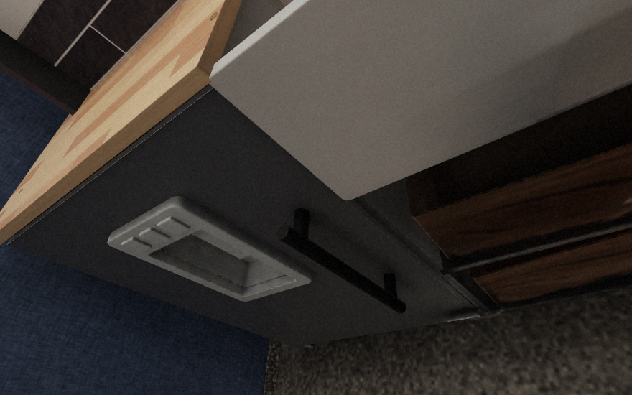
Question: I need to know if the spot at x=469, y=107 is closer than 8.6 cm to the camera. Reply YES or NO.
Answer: NO

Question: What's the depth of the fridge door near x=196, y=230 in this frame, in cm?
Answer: I'd say 33 cm.

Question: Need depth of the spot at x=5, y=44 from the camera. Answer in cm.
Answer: It's roughly 44 cm from the lens.

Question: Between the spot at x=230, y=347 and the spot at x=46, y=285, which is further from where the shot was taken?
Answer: the spot at x=230, y=347

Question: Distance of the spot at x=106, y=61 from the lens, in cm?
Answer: The spot at x=106, y=61 sits about 47 cm away.

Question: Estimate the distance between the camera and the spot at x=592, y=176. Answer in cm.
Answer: Roughly 29 cm from the viewpoint.

